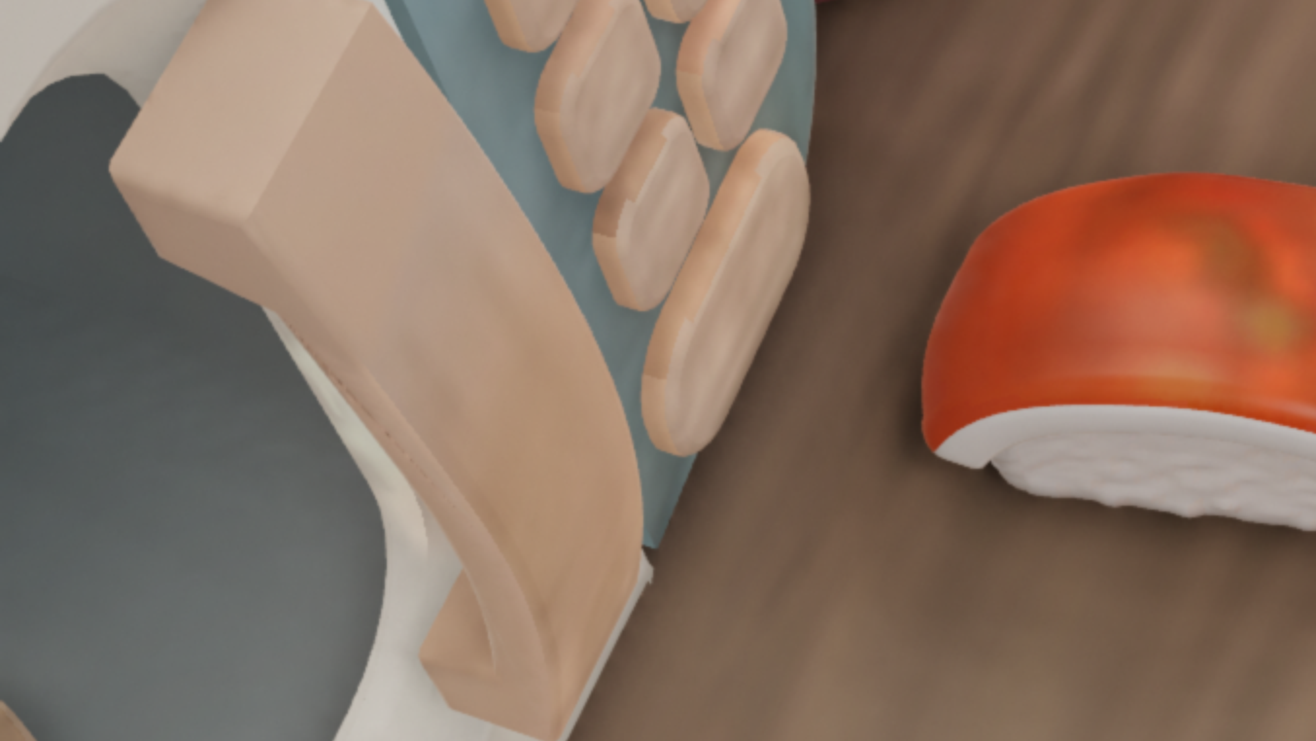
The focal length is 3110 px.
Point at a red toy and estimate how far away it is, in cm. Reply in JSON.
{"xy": [1227, 403], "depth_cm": 30.3}
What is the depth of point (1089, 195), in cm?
32.0
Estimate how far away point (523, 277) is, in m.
0.249
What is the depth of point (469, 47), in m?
0.266
